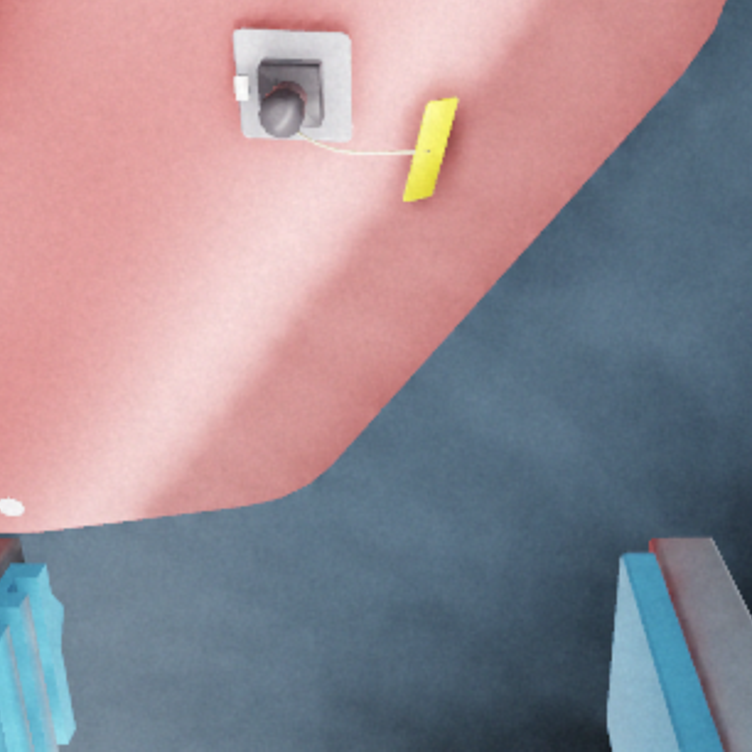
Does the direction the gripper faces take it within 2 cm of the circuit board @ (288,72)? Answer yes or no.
no
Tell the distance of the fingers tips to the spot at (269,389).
about 31.4 cm
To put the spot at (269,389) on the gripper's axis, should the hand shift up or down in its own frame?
down
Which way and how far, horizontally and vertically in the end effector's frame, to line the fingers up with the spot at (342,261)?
left 2.6 cm and down 5.6 cm
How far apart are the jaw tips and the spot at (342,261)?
about 27.3 cm
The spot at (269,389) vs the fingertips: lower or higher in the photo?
higher
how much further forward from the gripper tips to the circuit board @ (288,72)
about 22.9 cm
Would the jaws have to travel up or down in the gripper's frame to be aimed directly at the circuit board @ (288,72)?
up
